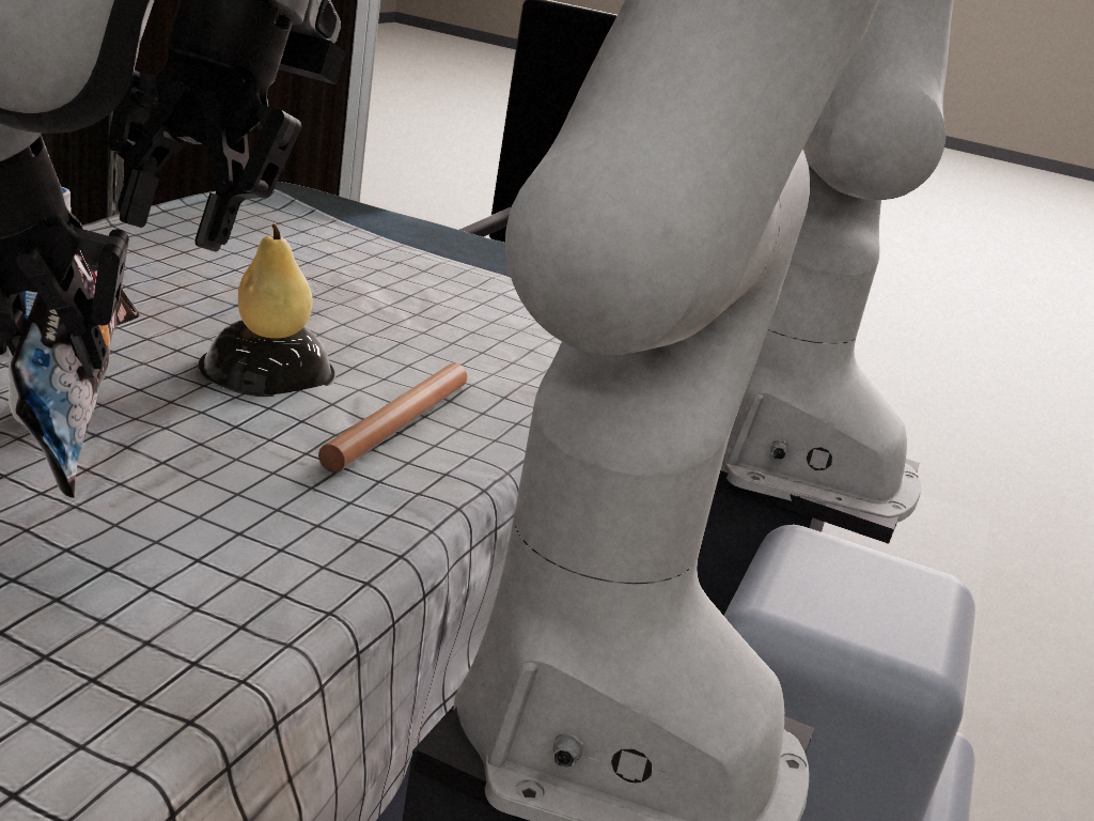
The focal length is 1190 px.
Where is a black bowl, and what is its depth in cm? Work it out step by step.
Position in the image: (236, 355)
Opposite edges: (205, 353), (334, 368)
Apparent span = √((334 - 205)² + (368 - 353)²) = 130 px
Real span ≈ 12.8 cm
Depth = focal length × real span / apparent span = 1190 × 12.8 / 130 = 117.2 cm
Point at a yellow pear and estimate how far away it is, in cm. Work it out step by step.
Position in the image: (276, 298)
Opposite edges: (238, 300), (300, 270)
Apparent span = √((300 - 238)² + (300 - 270)²) = 69 px
Real span ≈ 6.6 cm
Depth = focal length × real span / apparent span = 1190 × 6.6 / 69 = 113.8 cm
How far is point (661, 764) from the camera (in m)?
0.663
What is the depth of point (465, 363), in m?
1.281
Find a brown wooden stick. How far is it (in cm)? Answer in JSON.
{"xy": [395, 411], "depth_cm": 108.4}
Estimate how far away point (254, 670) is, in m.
0.749
